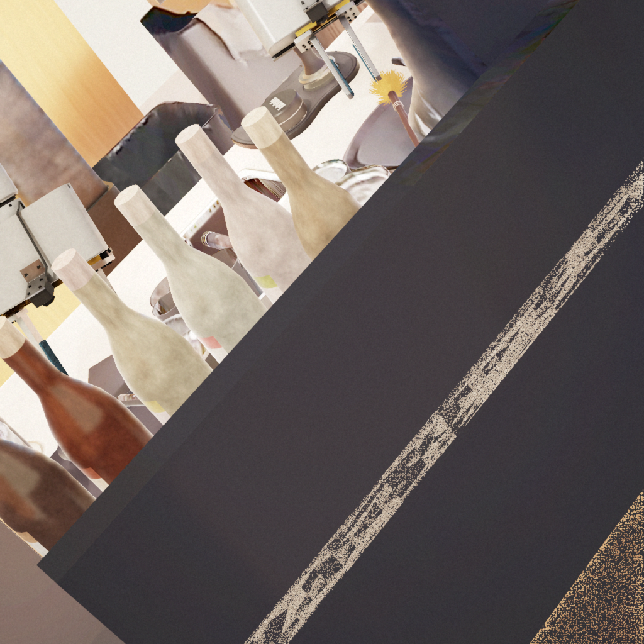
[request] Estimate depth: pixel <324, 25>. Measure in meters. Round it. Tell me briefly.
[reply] I'd say 1.5 meters.
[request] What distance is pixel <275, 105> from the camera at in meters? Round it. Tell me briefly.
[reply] Somewhere near 1.7 meters.
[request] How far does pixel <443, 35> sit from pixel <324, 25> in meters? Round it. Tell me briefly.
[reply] I'd say 0.4 meters.
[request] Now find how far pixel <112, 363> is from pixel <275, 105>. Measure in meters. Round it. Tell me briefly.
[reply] roughly 0.5 meters
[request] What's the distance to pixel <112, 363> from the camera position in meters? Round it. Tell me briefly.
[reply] It's about 1.4 meters away.
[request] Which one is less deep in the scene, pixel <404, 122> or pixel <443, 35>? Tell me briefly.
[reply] Pixel <443, 35> is nearer the lens.
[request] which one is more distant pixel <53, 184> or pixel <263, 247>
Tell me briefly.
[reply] Pixel <53, 184> is farther.
